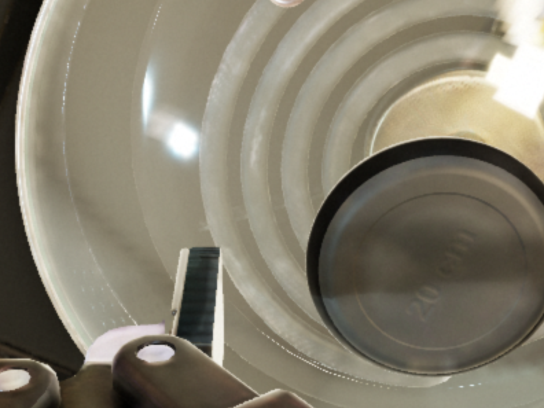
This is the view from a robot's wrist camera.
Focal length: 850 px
Prompt: Is it more than 30 centimetres from the camera to the spot at [440, 334]?
Response: nope

Prompt: Which lies at the greater depth: the spot at [433, 278] or the spot at [24, 356]?
Response: spot at [24, 356]

Prompt: How far does the spot at [164, 356] lie from the point of view of this shot in centimetres? Digits only.
Response: 11.4

